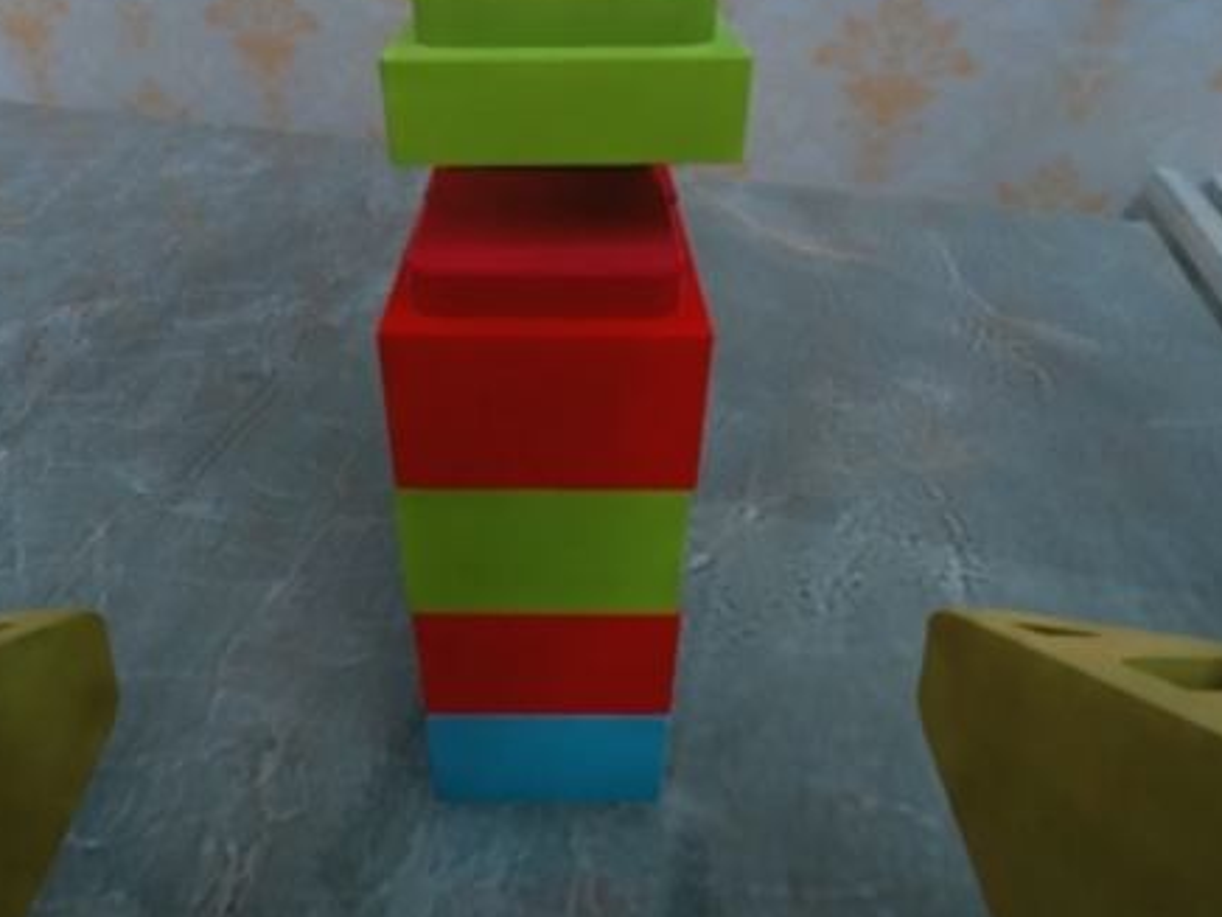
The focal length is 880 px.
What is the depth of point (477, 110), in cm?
7.6
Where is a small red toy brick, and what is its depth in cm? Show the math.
Pixel: (612, 323)
Edge pixels: (378, 329), (711, 329)
Apparent size = 711 - 378 = 333 px
Actual size: about 3.1 cm
Distance = focal length * actual size / apparent size = 880 * 3.1 / 333 = 8.2 cm
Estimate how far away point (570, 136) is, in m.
0.077
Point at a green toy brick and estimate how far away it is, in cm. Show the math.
Pixel: (618, 556)
Edge pixels: (398, 546), (683, 556)
Apparent size = sqrt((683 - 398)^2 + (556 - 546)^2) = 285 px
Actual size: about 3.1 cm
Distance = focal length * actual size / apparent size = 880 * 3.1 / 285 = 9.6 cm
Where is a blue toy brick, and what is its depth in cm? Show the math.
Pixel: (587, 744)
Edge pixels: (429, 757), (663, 759)
Apparent size = sqrt((663 - 429)^2 + (759 - 757)^2) = 234 px
Actual size: about 3.1 cm
Distance = focal length * actual size / apparent size = 880 * 3.1 / 234 = 11.7 cm
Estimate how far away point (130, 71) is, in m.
0.454
